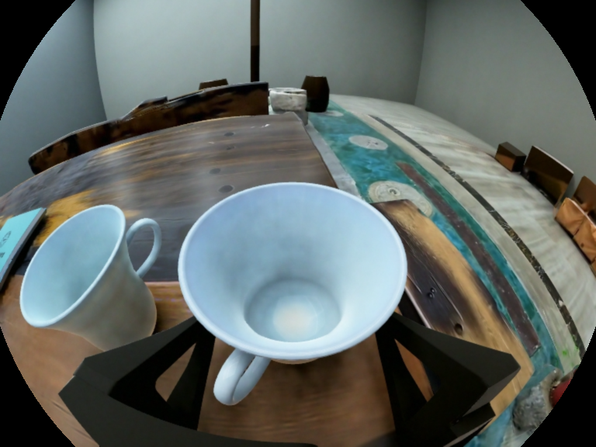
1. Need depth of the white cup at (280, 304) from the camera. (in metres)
Its depth is about 0.135 metres.
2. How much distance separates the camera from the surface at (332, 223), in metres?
0.112 metres.
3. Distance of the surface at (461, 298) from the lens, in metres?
It's 0.449 metres away.
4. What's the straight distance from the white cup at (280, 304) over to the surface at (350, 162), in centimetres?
About 191.6 centimetres.
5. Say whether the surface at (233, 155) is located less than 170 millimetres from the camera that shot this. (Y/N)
N.
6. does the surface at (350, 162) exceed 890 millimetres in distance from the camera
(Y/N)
Y.
